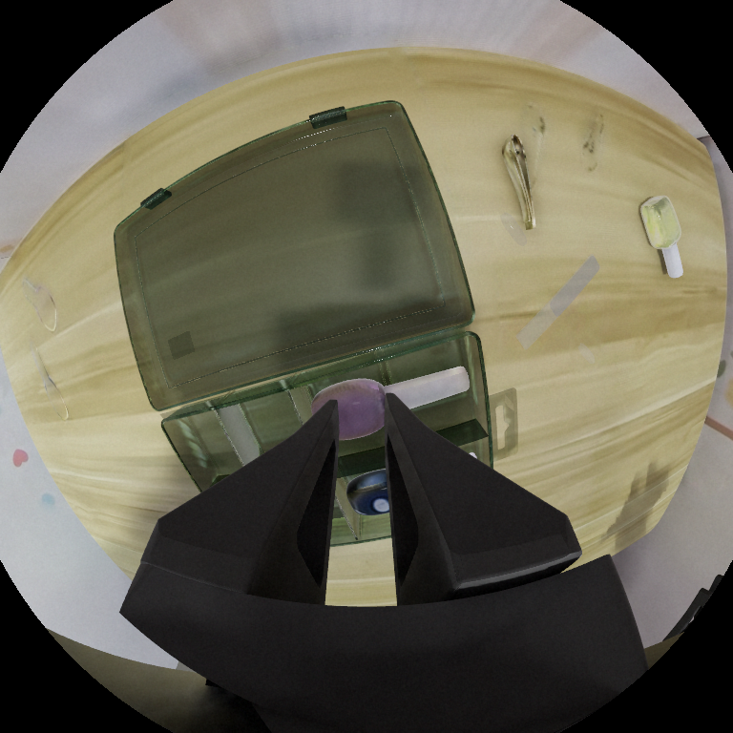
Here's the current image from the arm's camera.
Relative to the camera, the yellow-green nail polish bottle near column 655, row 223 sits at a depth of 11 cm.
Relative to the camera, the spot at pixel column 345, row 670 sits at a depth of 2 cm.
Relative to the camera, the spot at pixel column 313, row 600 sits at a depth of 5 cm.
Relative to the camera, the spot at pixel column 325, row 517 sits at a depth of 8 cm.
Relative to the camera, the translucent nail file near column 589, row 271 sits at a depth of 14 cm.
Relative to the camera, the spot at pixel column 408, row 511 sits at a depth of 8 cm.
